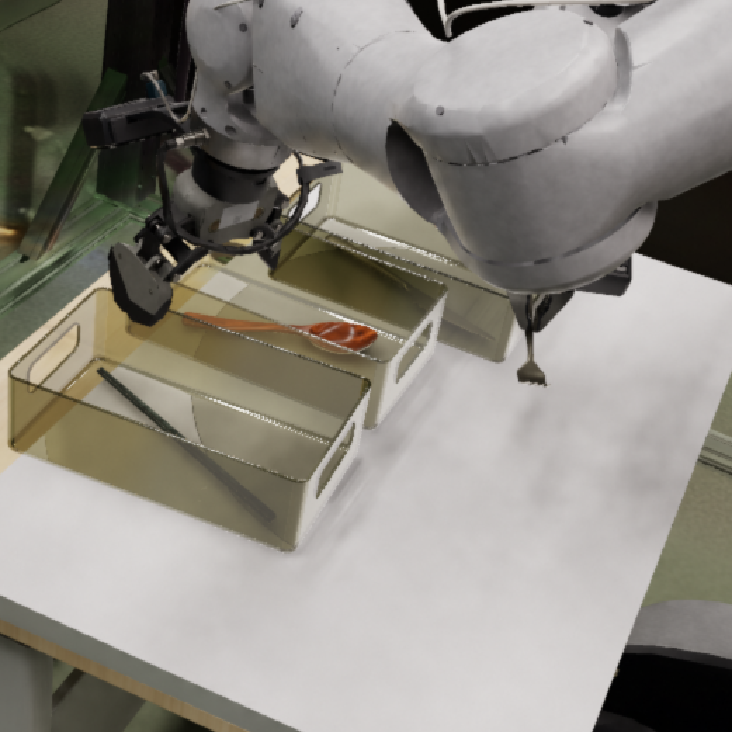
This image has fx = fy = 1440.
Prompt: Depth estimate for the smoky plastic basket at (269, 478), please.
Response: The smoky plastic basket at (269, 478) sits about 1086 mm away.

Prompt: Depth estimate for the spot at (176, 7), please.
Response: The spot at (176, 7) sits about 2718 mm away.

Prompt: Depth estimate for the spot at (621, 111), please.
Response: The spot at (621, 111) sits about 649 mm away.

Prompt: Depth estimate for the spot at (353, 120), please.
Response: The spot at (353, 120) sits about 754 mm away.

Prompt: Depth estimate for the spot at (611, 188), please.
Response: The spot at (611, 188) sits about 658 mm away.

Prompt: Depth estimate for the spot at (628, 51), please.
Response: The spot at (628, 51) sits about 659 mm away.

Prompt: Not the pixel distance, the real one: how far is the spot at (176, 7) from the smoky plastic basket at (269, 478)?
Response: Around 1822 mm.

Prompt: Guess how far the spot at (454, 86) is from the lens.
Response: It's about 660 mm away.

